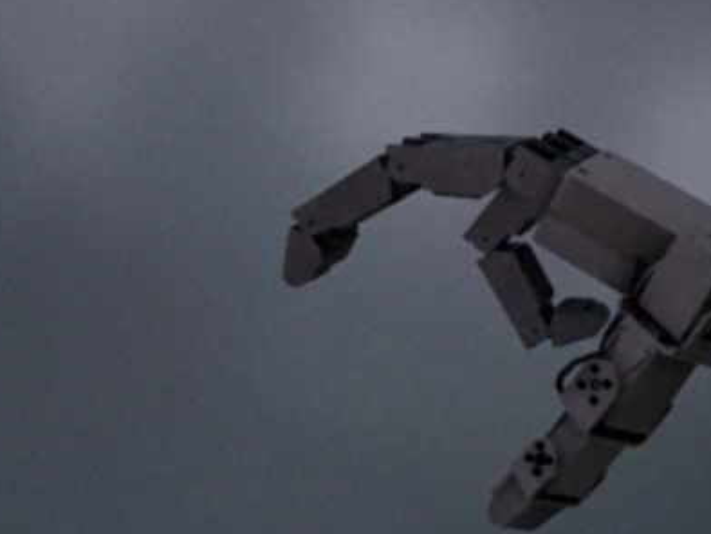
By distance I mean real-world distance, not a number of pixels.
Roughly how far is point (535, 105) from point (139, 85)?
2.144 ft

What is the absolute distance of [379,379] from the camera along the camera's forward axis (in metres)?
1.512

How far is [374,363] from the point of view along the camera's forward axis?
152.2 centimetres

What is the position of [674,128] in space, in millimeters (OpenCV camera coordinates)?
(492, -213, 1587)

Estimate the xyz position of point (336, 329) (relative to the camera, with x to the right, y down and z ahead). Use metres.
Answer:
(-0.027, 0.090, 1.550)

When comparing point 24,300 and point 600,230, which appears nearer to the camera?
point 600,230

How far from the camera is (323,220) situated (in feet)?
1.582

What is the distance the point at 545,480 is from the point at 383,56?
1367 mm

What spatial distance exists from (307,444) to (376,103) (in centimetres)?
55.2

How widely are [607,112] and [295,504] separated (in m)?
0.752

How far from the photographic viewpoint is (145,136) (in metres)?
1.721

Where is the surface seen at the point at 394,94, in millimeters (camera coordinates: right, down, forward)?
(62, -278, 1682)

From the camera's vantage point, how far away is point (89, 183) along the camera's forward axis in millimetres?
1703

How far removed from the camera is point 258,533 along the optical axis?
57.46 inches

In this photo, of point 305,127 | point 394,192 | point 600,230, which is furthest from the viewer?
point 305,127

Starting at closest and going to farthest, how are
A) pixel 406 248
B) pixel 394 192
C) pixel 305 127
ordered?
pixel 394 192, pixel 406 248, pixel 305 127

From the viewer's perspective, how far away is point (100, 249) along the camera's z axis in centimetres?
165.6

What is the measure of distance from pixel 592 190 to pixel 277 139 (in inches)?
50.73

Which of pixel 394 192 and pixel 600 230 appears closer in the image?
pixel 600 230

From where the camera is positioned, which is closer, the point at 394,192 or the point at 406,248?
the point at 394,192

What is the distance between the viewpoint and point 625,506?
139.7 cm

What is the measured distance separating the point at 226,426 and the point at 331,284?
9.98 inches

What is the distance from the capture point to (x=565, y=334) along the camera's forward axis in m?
0.509
